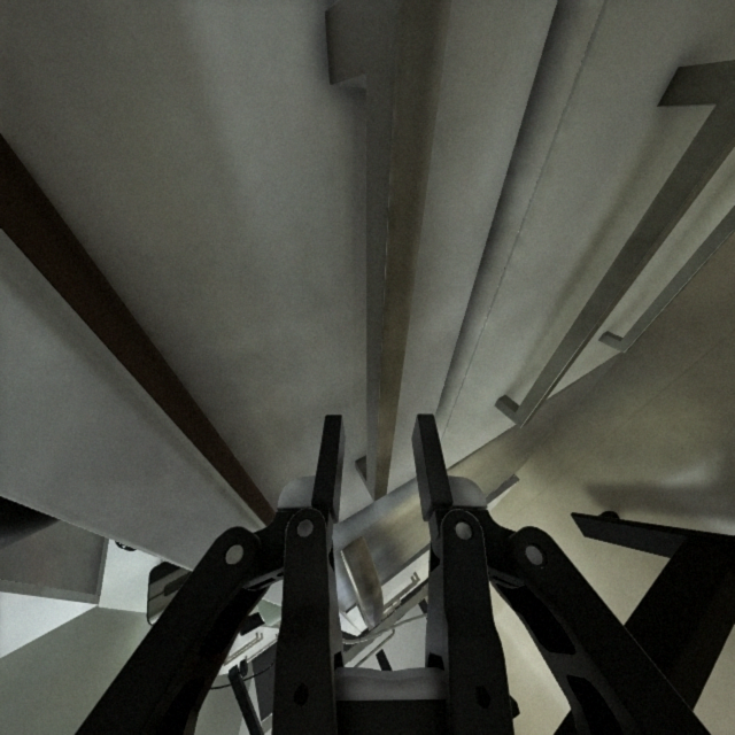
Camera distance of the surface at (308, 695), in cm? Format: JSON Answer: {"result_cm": 5.1}
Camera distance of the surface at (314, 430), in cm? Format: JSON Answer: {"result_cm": 15.7}
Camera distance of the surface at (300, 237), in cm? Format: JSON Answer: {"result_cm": 8.7}
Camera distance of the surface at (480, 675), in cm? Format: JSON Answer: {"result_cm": 5.2}
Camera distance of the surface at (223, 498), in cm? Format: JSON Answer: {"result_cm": 10.9}
